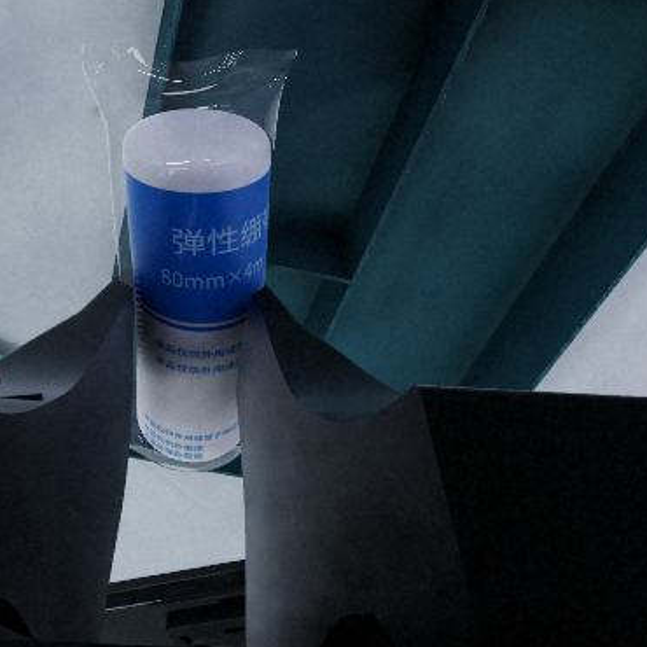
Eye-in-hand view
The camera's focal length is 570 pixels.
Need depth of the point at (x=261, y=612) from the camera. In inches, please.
Roughly 4.3 inches.
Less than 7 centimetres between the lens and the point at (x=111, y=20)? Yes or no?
No.
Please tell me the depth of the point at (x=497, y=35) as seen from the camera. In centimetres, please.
Roughly 17.0 centimetres.
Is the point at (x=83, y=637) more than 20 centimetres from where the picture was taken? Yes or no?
No.
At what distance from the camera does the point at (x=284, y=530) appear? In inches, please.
Roughly 3.5 inches.
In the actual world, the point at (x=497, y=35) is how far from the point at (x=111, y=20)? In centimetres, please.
Roughly 11.5 centimetres.
